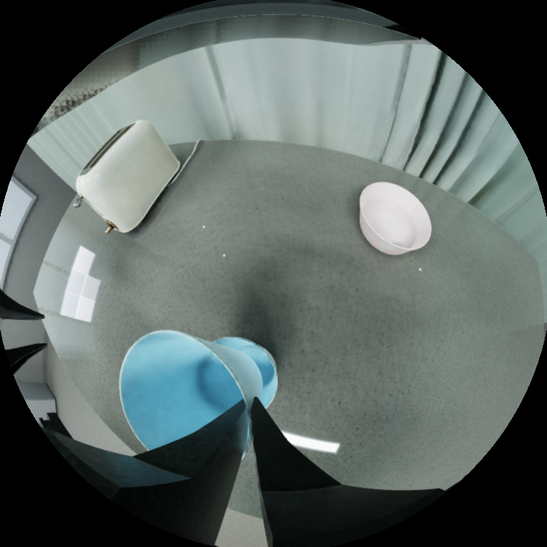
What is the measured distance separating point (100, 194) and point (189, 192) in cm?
18.5

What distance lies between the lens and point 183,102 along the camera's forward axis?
0.339 meters

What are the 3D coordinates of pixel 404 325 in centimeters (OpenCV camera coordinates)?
(18.5, 7.4, 22.2)

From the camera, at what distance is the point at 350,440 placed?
0.177 meters

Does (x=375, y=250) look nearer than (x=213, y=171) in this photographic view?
Yes

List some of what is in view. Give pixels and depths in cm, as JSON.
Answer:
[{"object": "pink bowl", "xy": [389, 213], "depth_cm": 27.7}, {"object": "cream white toaster", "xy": [129, 171], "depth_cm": 24.3}]

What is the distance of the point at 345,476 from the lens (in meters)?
0.153

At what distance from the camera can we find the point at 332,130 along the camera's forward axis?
341mm

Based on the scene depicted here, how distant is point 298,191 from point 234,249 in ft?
0.493

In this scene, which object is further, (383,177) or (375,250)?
(383,177)

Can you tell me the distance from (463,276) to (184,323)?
1.583 ft

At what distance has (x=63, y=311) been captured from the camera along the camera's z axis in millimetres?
303

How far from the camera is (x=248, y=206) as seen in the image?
316 millimetres

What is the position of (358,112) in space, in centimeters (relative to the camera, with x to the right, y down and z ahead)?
(17.1, -32.2, 26.4)

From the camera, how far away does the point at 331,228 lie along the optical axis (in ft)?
0.931

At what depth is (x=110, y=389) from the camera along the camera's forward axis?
228 mm

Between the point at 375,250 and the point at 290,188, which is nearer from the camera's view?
the point at 375,250

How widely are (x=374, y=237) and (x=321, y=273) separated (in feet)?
0.296
